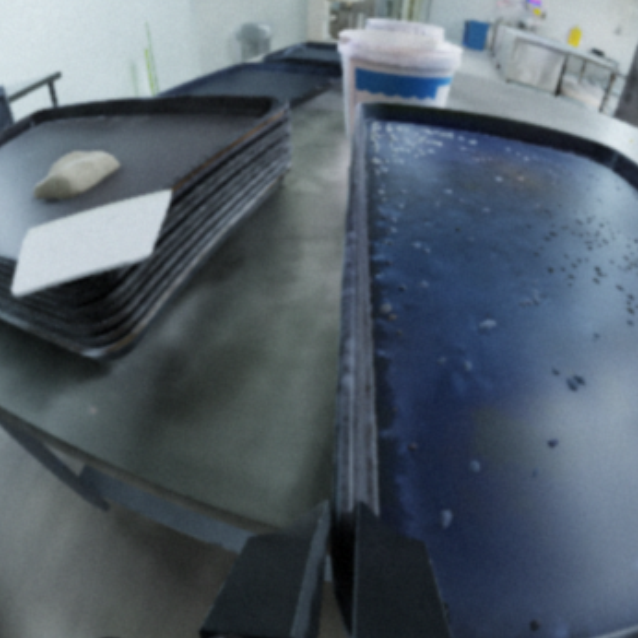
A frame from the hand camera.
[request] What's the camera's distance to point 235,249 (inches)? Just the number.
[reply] 17.9
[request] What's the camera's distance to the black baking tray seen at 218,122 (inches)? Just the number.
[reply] 20.3
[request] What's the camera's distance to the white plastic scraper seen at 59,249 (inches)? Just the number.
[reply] 10.3
